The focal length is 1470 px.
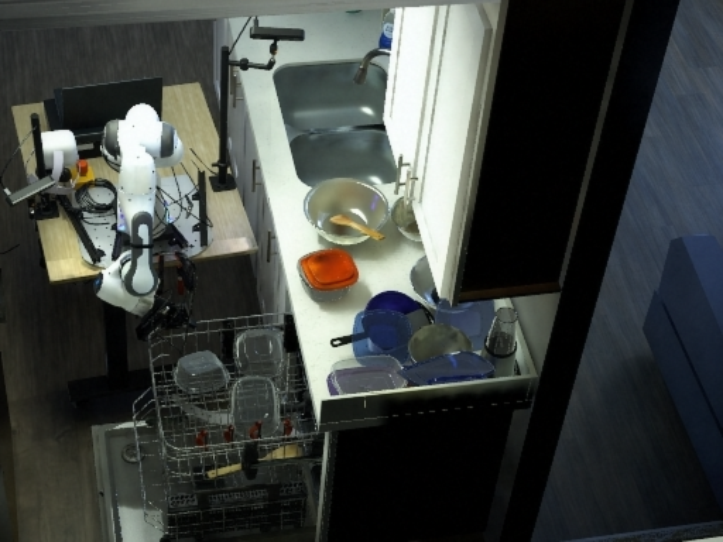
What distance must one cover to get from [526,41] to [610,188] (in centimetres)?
55.3

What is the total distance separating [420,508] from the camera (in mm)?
4838

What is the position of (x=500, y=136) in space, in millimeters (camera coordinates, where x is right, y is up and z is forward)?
(344, 334, 3628)

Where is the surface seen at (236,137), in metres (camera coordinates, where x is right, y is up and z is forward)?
(-0.512, 0.547, 6.009)

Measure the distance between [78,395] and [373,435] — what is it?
1346 mm

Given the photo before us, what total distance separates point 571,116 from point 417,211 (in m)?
0.716

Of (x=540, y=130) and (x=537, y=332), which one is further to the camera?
(x=537, y=332)

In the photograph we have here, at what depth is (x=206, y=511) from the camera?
470.6cm

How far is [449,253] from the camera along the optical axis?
390.2cm

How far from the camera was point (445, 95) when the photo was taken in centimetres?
381.3

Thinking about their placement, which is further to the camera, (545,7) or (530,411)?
(530,411)

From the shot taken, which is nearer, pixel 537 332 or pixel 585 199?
pixel 585 199

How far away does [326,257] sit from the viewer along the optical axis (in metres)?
4.628

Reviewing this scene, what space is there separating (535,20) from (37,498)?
8.846 ft

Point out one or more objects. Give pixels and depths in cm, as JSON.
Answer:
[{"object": "dishwasher rack", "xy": [317, 448], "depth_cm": 455.7}, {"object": "metal bowl", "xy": [350, 203], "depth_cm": 491.0}, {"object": "clear container", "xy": [263, 356], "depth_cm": 477.0}, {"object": "cabinet door", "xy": [417, 59], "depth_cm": 405.0}]

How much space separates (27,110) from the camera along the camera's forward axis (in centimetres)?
536.0

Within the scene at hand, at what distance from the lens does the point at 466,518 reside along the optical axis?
16.198 ft

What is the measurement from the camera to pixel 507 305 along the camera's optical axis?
14.817 feet
